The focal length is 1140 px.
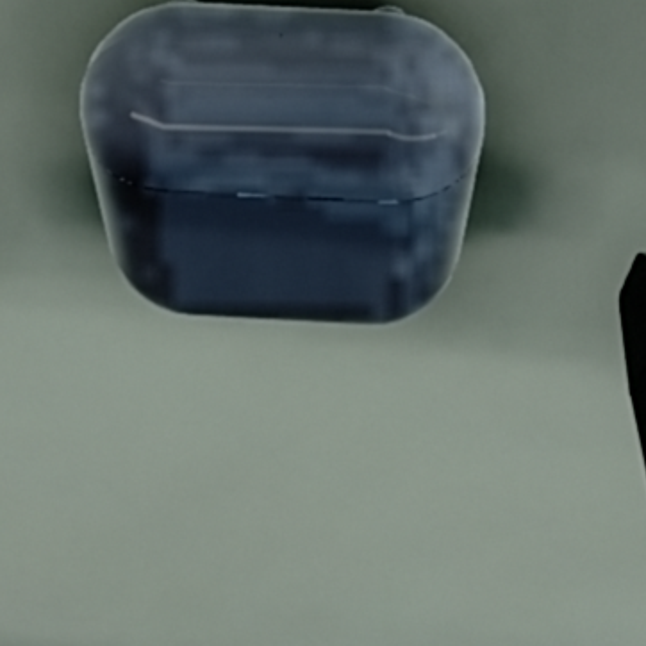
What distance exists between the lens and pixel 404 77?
0.380ft

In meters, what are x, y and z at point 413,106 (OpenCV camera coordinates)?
(0.009, -0.022, 0.116)

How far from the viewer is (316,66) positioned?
116 millimetres

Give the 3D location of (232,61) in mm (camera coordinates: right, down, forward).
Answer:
(-9, -27, 116)

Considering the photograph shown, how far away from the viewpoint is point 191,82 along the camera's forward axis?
0.380ft

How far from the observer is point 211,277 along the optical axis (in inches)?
5.43

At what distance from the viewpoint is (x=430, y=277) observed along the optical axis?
0.458ft

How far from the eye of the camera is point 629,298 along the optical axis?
15.0 centimetres

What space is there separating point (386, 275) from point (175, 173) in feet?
0.10

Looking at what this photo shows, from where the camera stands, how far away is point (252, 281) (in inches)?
5.43

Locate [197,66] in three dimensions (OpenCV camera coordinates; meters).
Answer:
(-0.013, -0.027, 0.116)

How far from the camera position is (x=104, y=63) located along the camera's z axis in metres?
0.12

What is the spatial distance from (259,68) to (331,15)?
11 millimetres

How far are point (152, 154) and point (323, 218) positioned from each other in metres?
0.02

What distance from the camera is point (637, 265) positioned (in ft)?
0.48

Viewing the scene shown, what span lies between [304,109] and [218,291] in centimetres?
3.2

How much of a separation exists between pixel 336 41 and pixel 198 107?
0.02 metres

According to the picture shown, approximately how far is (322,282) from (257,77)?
0.03 m
